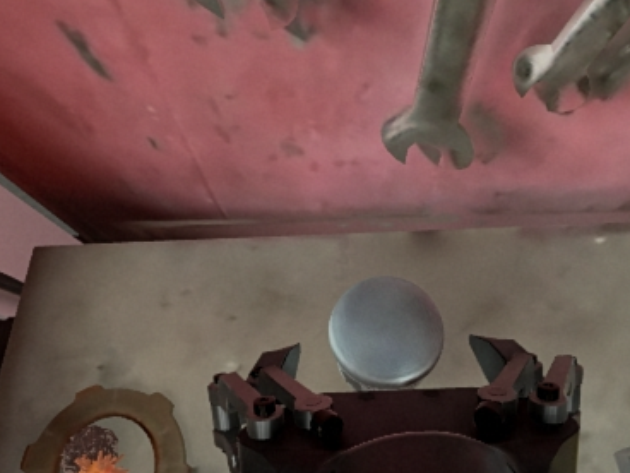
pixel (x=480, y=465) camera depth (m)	0.075
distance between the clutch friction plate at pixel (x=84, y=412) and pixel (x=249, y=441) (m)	0.214
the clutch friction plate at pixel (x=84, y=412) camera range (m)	0.278
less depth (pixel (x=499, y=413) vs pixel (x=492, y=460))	pixel (x=492, y=460)
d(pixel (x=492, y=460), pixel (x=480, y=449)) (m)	0.003
